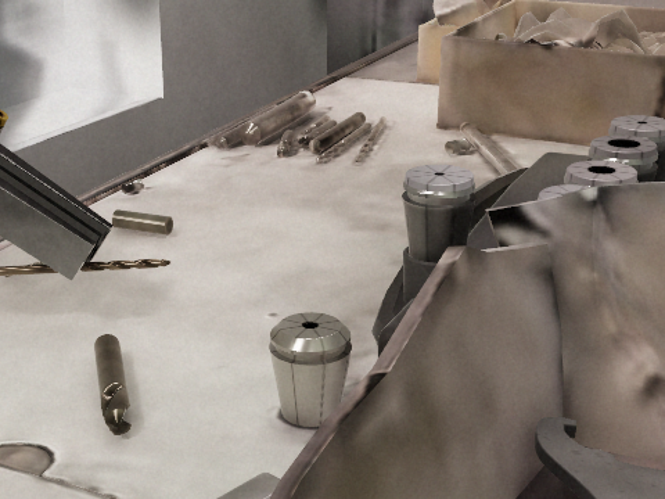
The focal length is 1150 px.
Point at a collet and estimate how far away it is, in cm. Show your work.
Position in the image: (434, 186)
Endpoints: (404, 214), (472, 214)
Apparent size = 472 - 404 = 68 px
True size ~ 2.8 cm
Depth = focal length * true size / apparent size = 1150 * 2.8 / 68 = 47.4 cm
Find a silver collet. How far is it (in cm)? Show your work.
Position in the image: (317, 372)
Endpoints: (310, 312), (310, 426)
Apparent size = 426 - 312 = 114 px
True size ~ 4.4 cm
Depth = focal length * true size / apparent size = 1150 * 4.4 / 114 = 44.4 cm
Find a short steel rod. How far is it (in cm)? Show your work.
Position in the image: (132, 222)
Endpoints: (112, 218), (173, 226)
Apparent size = sqrt((173 - 112)**2 + (226 - 218)**2) = 62 px
True size ~ 3.6 cm
Depth = focal length * true size / apparent size = 1150 * 3.6 / 62 = 66.8 cm
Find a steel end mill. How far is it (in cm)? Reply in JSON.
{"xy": [108, 366], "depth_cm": 47.2}
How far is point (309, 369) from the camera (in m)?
0.429
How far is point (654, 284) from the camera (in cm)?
39.2
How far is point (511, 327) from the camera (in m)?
0.387
